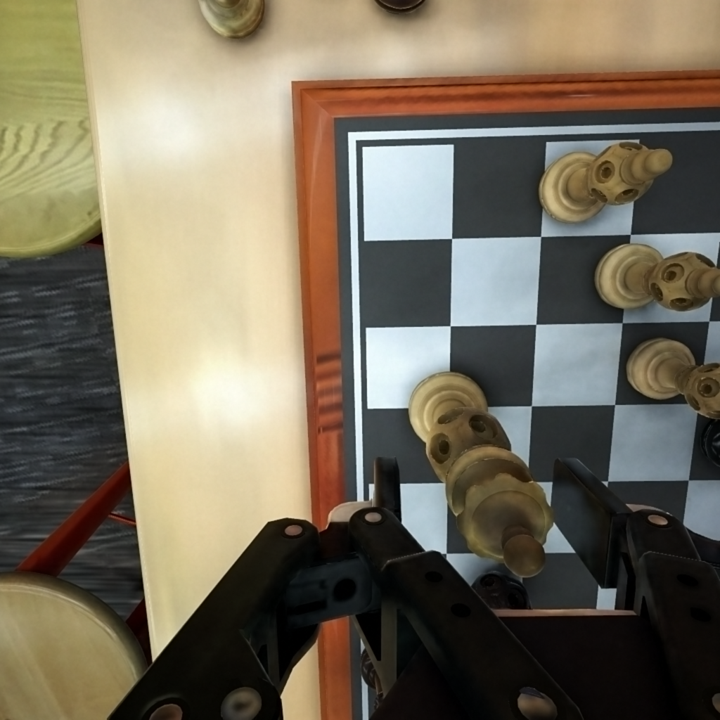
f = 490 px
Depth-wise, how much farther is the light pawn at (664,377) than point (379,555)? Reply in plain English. The light pawn at (664,377) is 0.113 meters farther back.
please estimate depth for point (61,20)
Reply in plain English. Roughly 0.504 meters.
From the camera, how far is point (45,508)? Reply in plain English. 1.373 meters, roughly.
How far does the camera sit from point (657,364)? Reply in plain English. The camera is 0.217 meters from point (657,364).
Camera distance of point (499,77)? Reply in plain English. Its depth is about 0.211 meters.
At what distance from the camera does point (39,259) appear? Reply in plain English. Estimated at 1.227 meters.
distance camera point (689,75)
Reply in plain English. It's about 0.209 meters away.
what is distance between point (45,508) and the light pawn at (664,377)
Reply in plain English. Close to 1.595 meters.
